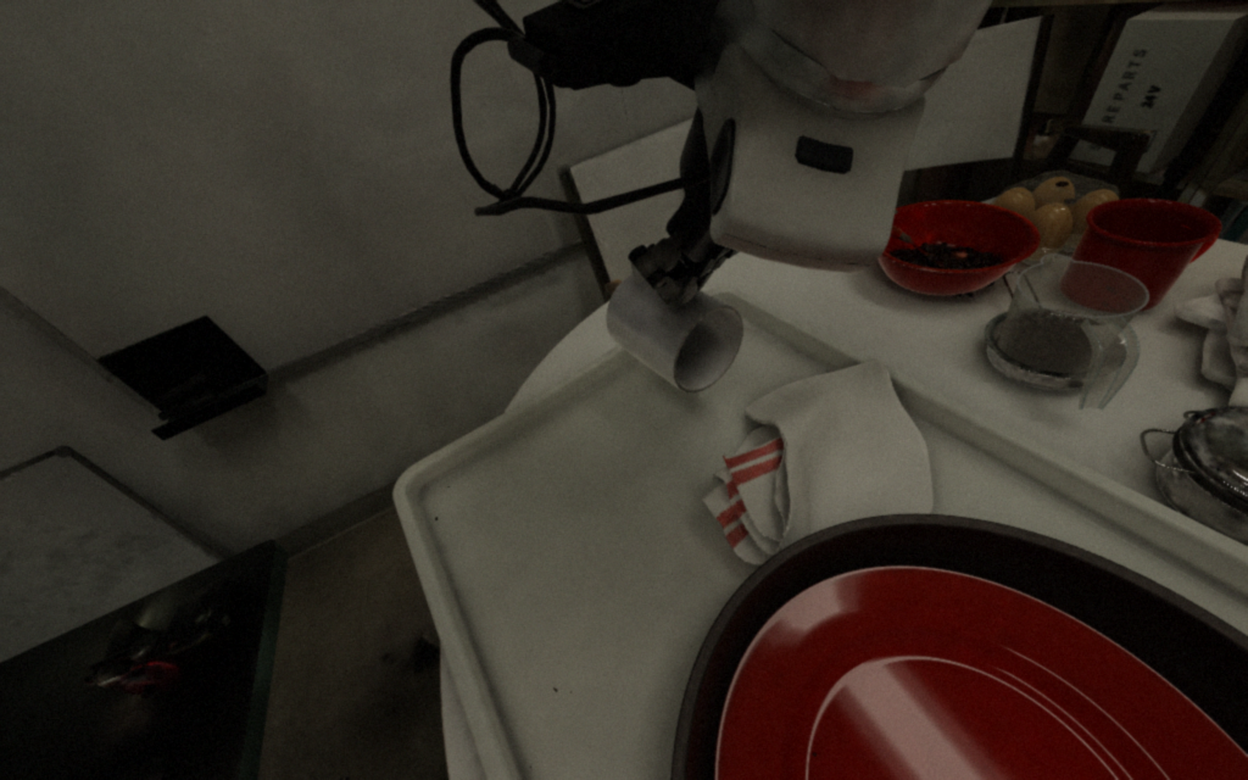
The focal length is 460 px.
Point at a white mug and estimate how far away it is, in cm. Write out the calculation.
Position in the image: (702, 336)
Edges: (616, 288), (731, 364)
Apparent size = sqrt((731 - 616)**2 + (364 - 288)**2) = 138 px
Real size ~ 12.4 cm
Depth = focal length * real size / apparent size = 460 * 12.4 / 138 = 41.3 cm
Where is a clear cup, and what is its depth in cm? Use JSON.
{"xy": [1043, 311], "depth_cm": 37.6}
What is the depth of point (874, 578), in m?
0.309
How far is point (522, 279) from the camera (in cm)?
118.6
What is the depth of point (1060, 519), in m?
0.337
